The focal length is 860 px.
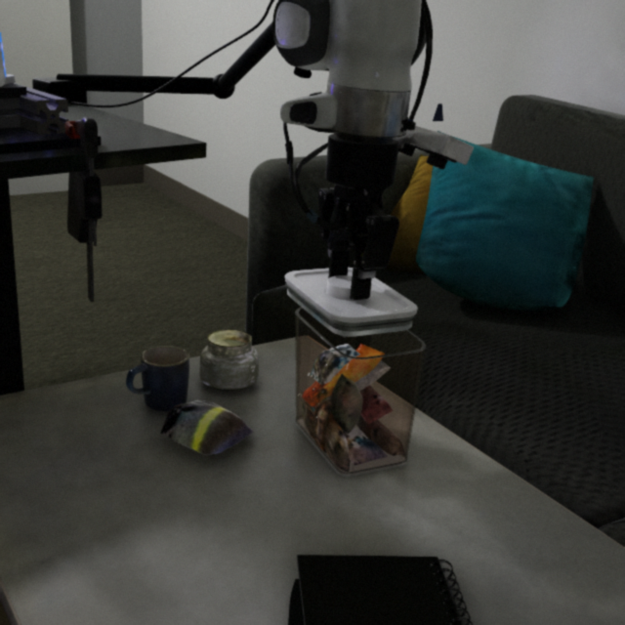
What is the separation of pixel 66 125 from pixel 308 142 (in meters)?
1.781

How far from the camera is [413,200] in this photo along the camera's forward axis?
169.2 cm

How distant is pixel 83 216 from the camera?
111.5cm

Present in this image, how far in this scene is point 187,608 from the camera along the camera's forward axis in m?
0.747

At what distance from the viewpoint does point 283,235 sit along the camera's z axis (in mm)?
1647

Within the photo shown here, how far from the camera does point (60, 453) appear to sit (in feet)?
3.193

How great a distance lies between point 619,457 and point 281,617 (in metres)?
0.604

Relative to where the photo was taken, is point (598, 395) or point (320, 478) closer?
point (320, 478)

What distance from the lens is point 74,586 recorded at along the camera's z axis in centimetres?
76.7

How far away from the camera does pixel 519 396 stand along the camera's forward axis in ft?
4.084

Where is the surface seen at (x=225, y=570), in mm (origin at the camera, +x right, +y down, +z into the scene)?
(-81, 241, 798)

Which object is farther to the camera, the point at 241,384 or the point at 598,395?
the point at 598,395

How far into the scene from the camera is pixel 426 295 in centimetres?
155.6

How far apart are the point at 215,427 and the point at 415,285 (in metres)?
0.727

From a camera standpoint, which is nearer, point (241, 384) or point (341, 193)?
point (341, 193)

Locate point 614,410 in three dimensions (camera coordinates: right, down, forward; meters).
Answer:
(0.440, 0.143, 1.247)

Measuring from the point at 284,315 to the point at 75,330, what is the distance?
106.6 centimetres
